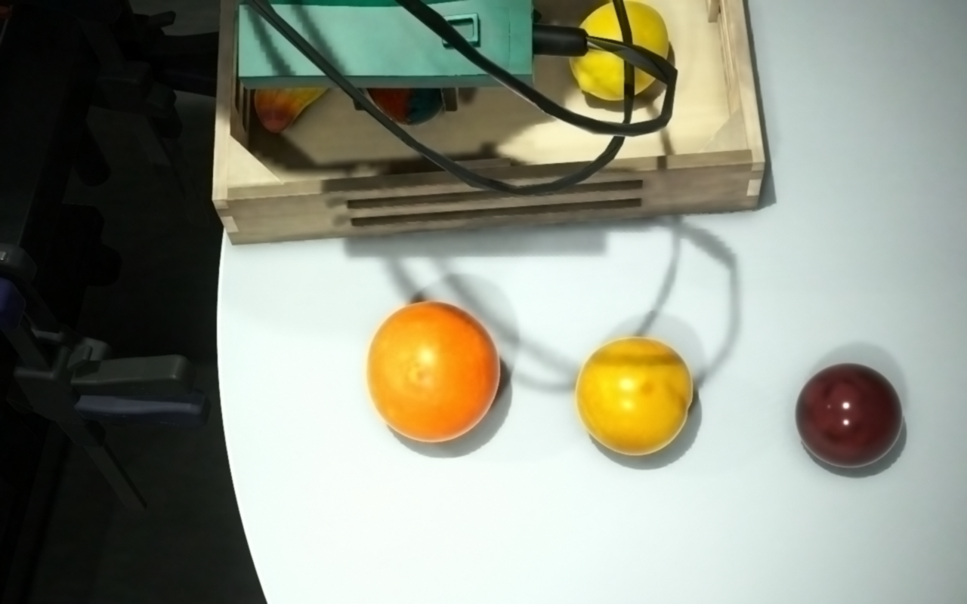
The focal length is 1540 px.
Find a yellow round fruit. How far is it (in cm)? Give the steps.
Position in the image: (637, 386)
Opposite edges: (614, 450), (651, 339)
Size in pixels = √((651 − 614)² + (450 − 339)²) = 117 px
True size ≈ 6.0 cm
Depth = focal length × true size / size in pixels = 1540 × 6.0 / 117 = 79.0 cm
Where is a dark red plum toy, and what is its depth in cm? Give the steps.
Position in the image: (862, 399)
Opposite edges: (794, 414), (902, 414)
Size in pixels = 902 − 794 = 108 px
True size ≈ 5.4 cm
Depth = focal length × true size / size in pixels = 1540 × 5.4 / 108 = 77.0 cm
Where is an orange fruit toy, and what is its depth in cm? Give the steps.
Position in the image: (421, 365)
Opposite edges: (433, 301), (433, 441)
Size in pixels = 441 − 301 = 140 px
True size ≈ 7.2 cm
Depth = focal length × true size / size in pixels = 1540 × 7.2 / 140 = 79.2 cm
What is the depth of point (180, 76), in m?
1.01
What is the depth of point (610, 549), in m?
0.79
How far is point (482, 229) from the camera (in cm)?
88.0
